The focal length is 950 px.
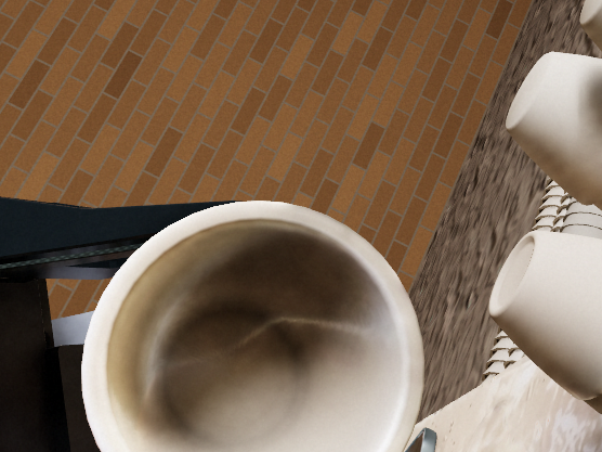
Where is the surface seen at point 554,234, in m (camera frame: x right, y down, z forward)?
(0.102, 0.003, 0.380)

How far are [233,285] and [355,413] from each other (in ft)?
0.140

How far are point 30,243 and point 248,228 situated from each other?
0.049 m

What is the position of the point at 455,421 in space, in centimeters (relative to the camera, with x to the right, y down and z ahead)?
(12.9, 16.4, 79.4)

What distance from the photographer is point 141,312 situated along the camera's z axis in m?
0.207

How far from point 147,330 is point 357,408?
0.166 ft

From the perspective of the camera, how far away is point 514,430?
2.129 feet

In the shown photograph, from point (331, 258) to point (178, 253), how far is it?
0.034m

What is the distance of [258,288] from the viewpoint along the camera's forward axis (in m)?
0.231

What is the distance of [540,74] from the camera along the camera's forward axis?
1.398 feet

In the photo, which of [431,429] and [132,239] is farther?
[431,429]

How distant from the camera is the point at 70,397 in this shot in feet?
0.840

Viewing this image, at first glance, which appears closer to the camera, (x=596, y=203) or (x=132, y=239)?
(x=132, y=239)

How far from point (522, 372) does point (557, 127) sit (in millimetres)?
319

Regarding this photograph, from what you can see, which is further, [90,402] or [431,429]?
[431,429]

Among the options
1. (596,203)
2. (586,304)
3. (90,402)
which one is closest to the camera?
(90,402)

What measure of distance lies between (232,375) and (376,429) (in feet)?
0.152

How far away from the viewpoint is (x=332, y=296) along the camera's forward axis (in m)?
0.220

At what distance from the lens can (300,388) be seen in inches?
9.31

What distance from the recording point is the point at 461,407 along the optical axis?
796 mm

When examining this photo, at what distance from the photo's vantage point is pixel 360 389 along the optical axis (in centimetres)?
21.6

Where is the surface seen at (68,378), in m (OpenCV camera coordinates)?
(-0.062, 0.041, 0.257)

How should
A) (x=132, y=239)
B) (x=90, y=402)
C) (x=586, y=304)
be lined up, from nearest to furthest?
(x=90, y=402), (x=132, y=239), (x=586, y=304)
